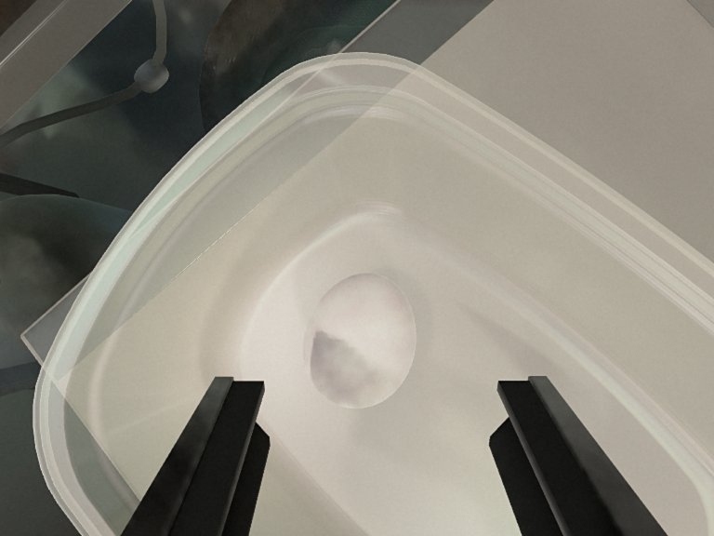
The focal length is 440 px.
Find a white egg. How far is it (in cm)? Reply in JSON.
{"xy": [365, 370], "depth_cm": 14.6}
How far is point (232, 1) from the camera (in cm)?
55.4
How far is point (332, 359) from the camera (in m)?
0.15
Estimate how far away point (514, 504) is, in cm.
9.5
